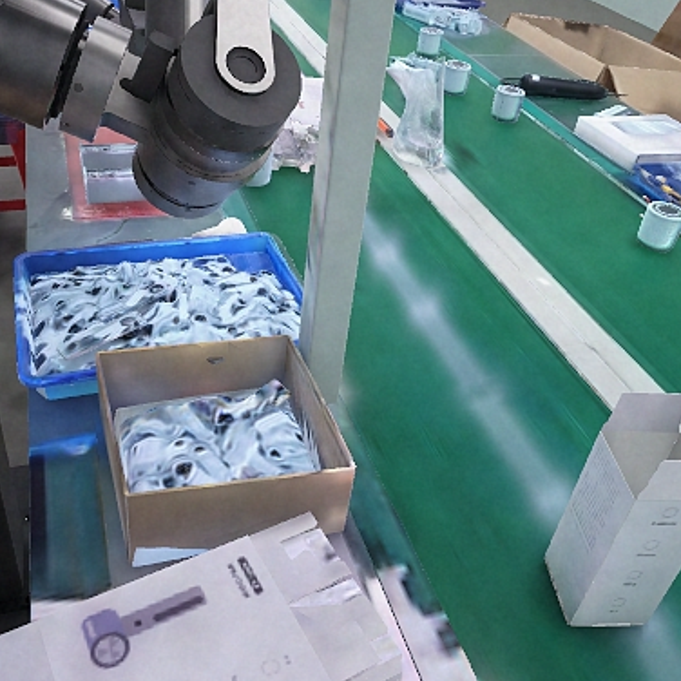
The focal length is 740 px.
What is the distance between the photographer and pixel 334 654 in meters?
0.51

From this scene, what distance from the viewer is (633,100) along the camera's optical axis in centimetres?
177.0

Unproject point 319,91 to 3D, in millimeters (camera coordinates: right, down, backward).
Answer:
(-38, -452, -1329)

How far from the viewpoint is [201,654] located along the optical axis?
500 mm

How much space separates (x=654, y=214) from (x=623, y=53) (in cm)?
132.0

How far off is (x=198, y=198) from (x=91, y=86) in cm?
10.2

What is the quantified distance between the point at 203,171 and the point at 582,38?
2.13m

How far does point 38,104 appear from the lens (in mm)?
427

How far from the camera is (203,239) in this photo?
93.7 cm

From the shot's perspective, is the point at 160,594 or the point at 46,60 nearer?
the point at 46,60

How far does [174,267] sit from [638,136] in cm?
99.7

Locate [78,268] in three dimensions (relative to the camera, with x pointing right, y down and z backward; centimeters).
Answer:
(-30.7, -8.4, -86.9)

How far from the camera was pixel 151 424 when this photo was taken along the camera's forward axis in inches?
27.38

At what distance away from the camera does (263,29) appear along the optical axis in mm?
433

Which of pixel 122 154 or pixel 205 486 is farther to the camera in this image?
pixel 122 154

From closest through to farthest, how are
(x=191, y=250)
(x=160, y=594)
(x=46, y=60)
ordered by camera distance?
(x=46, y=60) < (x=160, y=594) < (x=191, y=250)

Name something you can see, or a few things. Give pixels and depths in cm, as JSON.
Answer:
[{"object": "clear plastic bag", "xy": [421, 140], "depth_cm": 126.3}]

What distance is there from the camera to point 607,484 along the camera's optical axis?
1.841 feet
